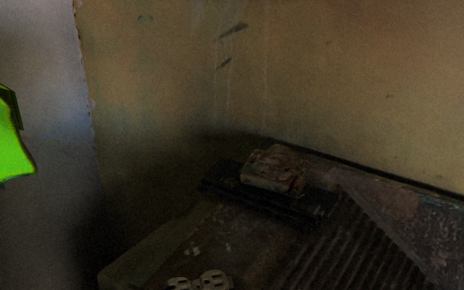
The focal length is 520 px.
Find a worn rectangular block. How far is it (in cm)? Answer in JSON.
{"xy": [256, 172], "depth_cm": 70.9}
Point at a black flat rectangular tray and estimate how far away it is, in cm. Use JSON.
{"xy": [312, 197], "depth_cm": 69.8}
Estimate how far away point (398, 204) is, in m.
0.74
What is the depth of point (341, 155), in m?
0.79
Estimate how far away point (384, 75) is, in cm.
69.8
